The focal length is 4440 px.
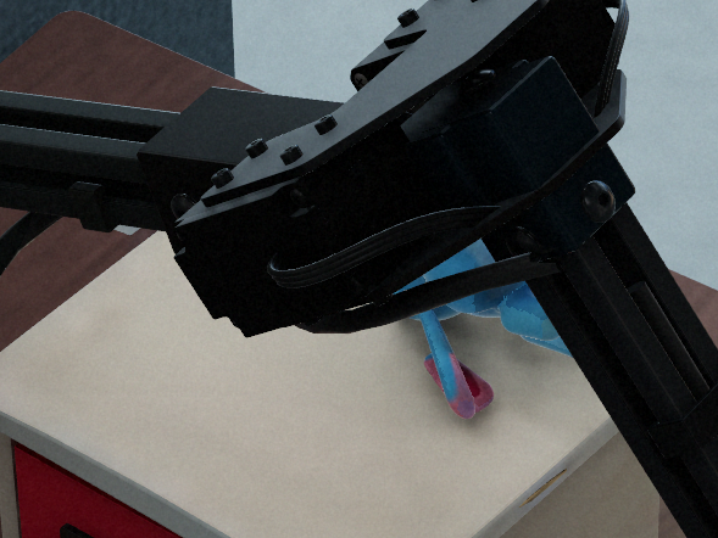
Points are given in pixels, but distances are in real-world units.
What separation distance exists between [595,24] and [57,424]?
30.6cm

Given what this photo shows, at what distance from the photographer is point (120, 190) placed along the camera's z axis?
3.330 ft

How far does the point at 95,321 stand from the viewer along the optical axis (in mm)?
1258

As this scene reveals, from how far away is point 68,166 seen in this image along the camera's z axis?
3.322ft

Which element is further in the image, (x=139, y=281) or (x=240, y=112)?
(x=139, y=281)

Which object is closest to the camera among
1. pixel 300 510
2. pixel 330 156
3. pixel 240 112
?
pixel 330 156

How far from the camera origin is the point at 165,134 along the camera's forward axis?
99.0 centimetres

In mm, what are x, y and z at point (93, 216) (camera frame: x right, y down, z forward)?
(-61, -12, 1015)

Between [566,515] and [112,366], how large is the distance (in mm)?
134

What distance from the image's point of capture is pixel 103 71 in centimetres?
151.4

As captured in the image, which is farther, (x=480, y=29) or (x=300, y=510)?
(x=300, y=510)

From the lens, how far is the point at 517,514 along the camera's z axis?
1.20 metres

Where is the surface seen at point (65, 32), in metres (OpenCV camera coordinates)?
(-0.101, -0.082, 1.531)

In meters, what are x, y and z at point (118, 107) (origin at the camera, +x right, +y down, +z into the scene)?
(-0.055, -0.037, 1.020)

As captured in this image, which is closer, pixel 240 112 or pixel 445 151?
pixel 445 151

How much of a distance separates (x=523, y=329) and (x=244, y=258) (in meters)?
0.29

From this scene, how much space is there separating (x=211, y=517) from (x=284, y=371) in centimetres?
6.3

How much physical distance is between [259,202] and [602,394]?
3.44 inches

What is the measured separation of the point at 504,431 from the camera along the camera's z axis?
1218mm

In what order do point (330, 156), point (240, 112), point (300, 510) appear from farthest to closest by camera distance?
1. point (300, 510)
2. point (240, 112)
3. point (330, 156)

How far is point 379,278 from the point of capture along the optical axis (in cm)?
91.6

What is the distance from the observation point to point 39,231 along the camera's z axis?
1.04m

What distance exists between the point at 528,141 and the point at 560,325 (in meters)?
0.04
